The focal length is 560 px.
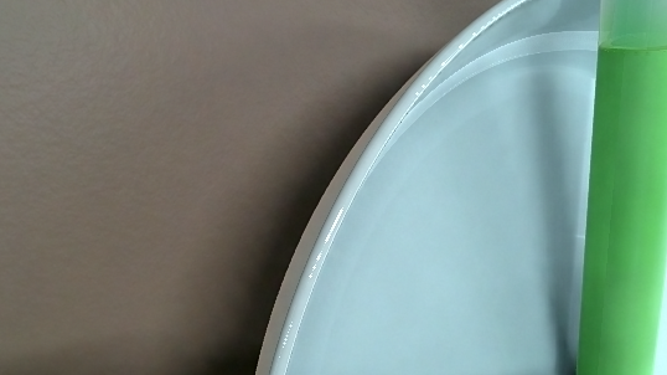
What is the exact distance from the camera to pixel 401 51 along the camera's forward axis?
0.137 meters

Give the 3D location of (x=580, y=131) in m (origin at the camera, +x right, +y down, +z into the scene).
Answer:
(0.060, -0.014, 0.143)

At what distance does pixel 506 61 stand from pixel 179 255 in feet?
0.261

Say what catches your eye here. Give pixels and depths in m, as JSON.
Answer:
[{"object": "green marker", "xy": [636, 181], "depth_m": 0.113}]

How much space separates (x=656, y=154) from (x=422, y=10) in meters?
0.061

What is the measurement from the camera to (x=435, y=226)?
11.6cm

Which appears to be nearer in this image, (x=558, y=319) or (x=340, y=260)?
(x=340, y=260)

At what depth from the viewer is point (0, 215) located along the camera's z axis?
8.8 centimetres

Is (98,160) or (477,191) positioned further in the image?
(477,191)

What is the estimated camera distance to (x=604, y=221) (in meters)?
0.120

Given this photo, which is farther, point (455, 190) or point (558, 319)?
point (558, 319)

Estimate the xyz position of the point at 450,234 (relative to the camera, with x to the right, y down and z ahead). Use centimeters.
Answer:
(2.4, 1.0, 11.9)

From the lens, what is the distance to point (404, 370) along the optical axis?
114mm

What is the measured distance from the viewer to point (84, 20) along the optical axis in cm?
9.4

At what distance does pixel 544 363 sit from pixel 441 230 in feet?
0.172

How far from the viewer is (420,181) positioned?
113 millimetres

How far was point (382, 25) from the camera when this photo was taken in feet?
0.436

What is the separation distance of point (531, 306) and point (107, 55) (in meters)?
0.109
